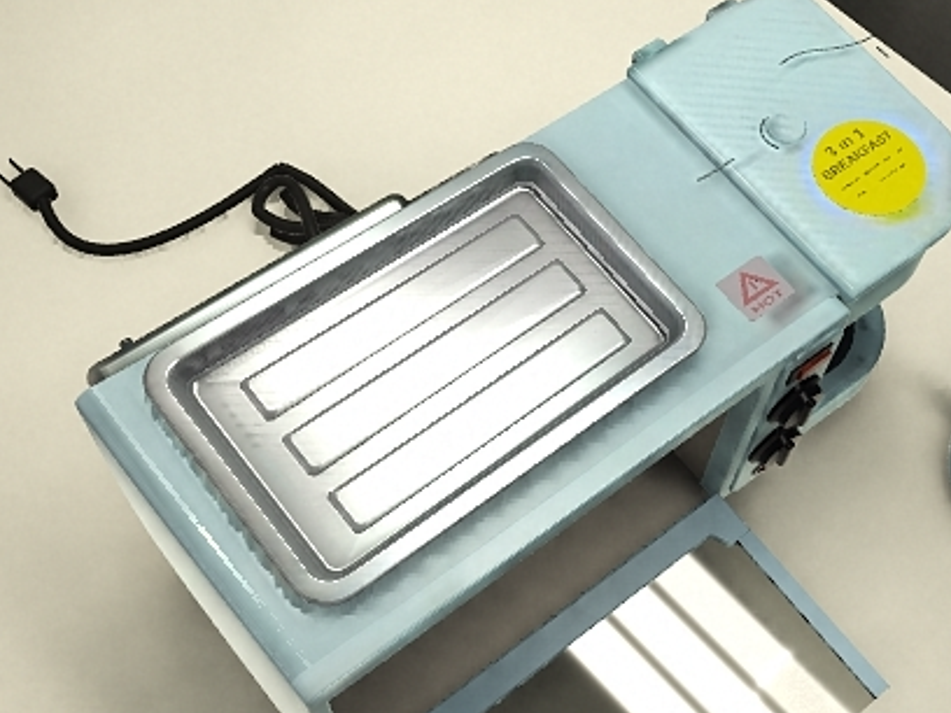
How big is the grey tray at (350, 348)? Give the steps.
Real size ≈ 22.5 cm
Edges: (224, 497), (615, 217)
Apparent size = √((615 − 224)² + (497 − 217)²) = 481 px
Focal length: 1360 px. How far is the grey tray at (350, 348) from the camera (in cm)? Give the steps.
Depth = focal length × real size ÷ apparent size = 1360 × 22.5 ÷ 481 = 63.6 cm
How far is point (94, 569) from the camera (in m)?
0.768
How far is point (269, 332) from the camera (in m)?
0.630
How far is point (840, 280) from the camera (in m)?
0.677
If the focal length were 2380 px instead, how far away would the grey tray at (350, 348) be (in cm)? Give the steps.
Depth = focal length × real size ÷ apparent size = 2380 × 22.5 ÷ 481 = 111.3 cm
